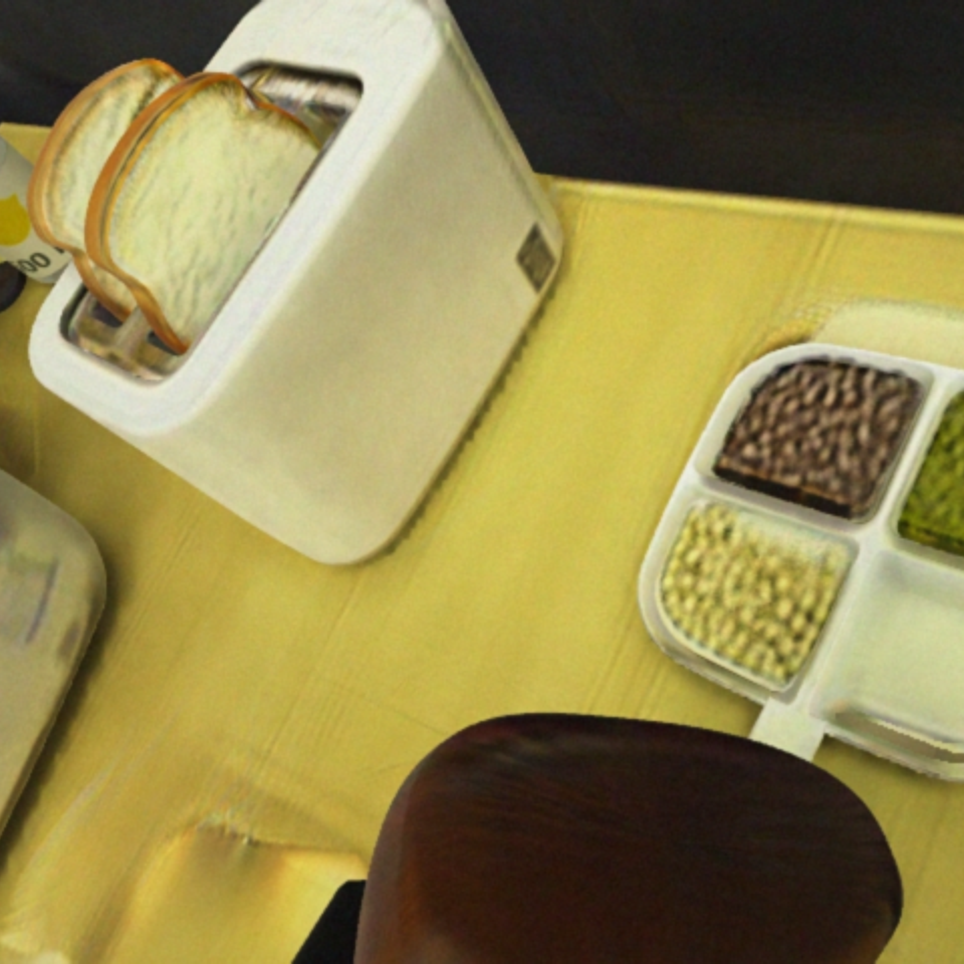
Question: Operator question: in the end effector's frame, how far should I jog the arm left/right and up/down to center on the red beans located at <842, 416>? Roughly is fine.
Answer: The in-plane displacement from the gripper axis to the red beans located at <842, 416> amounts to 17 cm right and 3 cm down.

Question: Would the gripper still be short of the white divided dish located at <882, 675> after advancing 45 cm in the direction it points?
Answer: no

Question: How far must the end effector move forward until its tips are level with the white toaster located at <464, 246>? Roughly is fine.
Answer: The white toaster located at <464, 246> is 34 cm ahead.

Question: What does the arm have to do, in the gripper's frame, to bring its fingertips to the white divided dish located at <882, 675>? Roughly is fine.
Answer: The fingertips will meet the white divided dish located at <882, 675> after a gripper-frame move of 17 cm right, 11 cm down and 22 cm forward.

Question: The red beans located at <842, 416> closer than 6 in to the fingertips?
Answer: no

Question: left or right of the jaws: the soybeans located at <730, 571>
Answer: Confirmed: right.

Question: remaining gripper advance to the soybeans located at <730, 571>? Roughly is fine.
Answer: About 26 cm, forward only.

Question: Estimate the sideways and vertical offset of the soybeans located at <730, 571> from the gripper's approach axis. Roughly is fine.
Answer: To center the soybeans located at <730, 571> on the tool axis, the gripper moves 12 cm right and 8 cm down.

